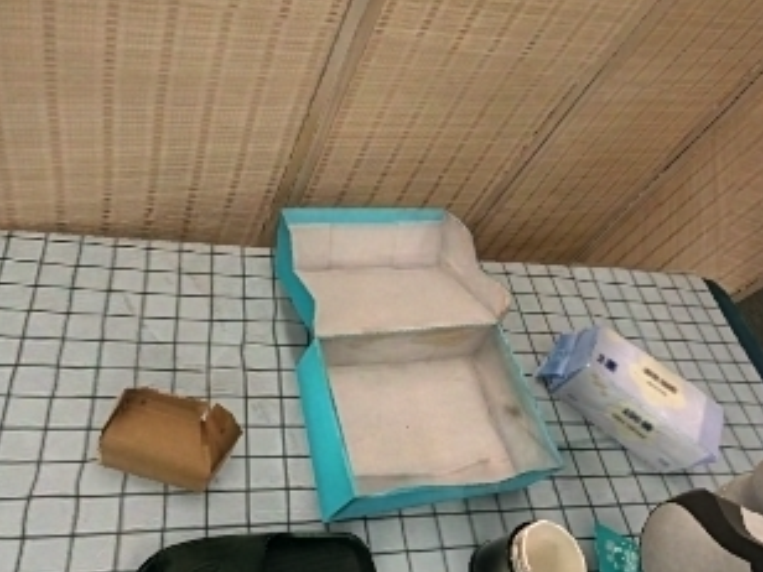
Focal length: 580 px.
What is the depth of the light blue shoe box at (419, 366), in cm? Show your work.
Actual span ≈ 42.6 cm
Edge pixels: (390, 208), (444, 502)
Span in pixels = √((444 - 390)² + (502 - 208)²) = 299 px
Depth = focal length · actual span / span in pixels = 580 · 42.6 / 299 = 82.6 cm
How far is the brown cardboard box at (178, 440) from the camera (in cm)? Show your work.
Actual span ≈ 13.5 cm
Edge pixels: (106, 420), (229, 454)
Span in pixels = √((229 - 106)² + (454 - 420)²) = 128 px
Depth = focal length · actual span / span in pixels = 580 · 13.5 / 128 = 61.2 cm
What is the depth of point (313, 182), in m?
0.98
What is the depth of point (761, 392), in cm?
100.6
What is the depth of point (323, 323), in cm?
75.4
